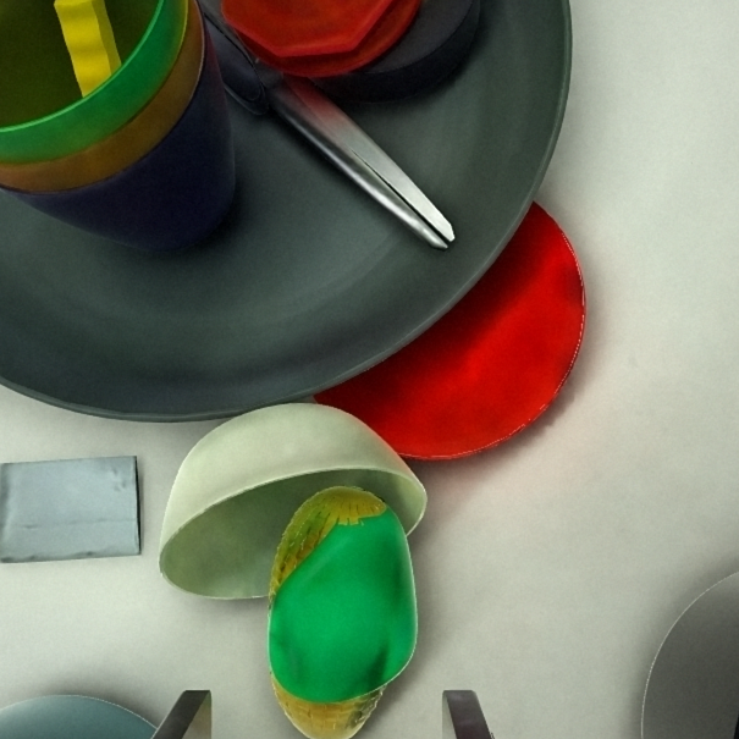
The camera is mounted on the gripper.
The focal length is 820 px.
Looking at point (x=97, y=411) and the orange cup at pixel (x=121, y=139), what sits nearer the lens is the orange cup at pixel (x=121, y=139).
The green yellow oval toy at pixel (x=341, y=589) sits 23.5 cm from the camera.
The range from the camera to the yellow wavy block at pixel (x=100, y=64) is 23.2 cm.
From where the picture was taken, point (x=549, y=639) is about 27.3 cm away.
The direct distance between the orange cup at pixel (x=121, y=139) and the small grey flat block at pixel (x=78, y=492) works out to 14.4 cm.
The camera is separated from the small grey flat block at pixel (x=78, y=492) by 29.0 cm.
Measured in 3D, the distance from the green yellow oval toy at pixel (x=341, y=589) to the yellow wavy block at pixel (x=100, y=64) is 16.4 cm.
